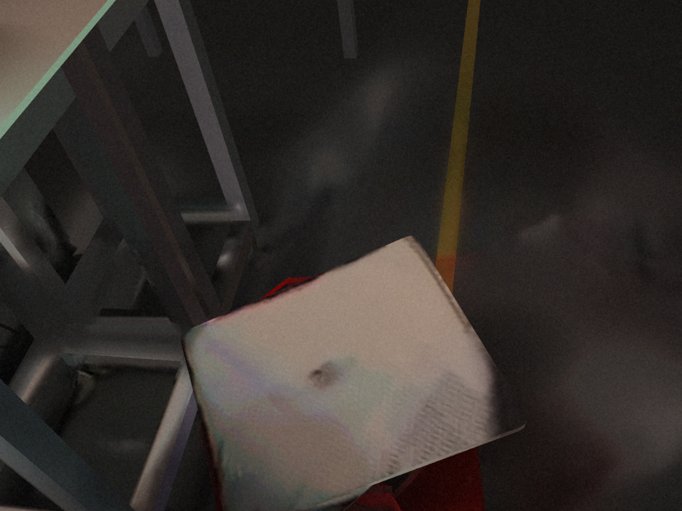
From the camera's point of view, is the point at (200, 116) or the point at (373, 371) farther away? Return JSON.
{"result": "point at (200, 116)"}
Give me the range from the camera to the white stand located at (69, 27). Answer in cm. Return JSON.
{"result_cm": 70.3}
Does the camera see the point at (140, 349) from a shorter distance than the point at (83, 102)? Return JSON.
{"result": false}
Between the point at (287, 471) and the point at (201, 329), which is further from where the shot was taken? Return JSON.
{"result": "point at (201, 329)"}
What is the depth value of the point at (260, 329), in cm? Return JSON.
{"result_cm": 75.1}
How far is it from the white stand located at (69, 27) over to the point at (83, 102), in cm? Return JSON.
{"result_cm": 9.2}
